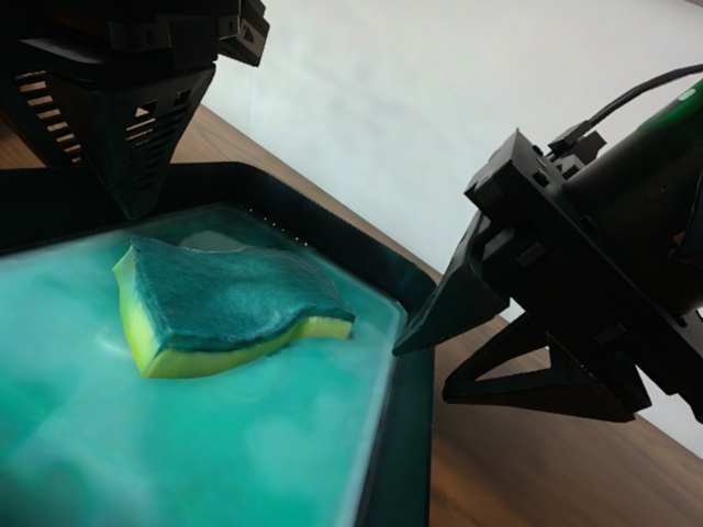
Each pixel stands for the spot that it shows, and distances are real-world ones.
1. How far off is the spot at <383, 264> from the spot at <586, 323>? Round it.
Just about 20 cm.
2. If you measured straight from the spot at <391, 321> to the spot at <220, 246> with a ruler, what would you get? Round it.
About 13 cm apart.
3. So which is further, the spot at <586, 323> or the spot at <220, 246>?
The spot at <220, 246> sits farther back.
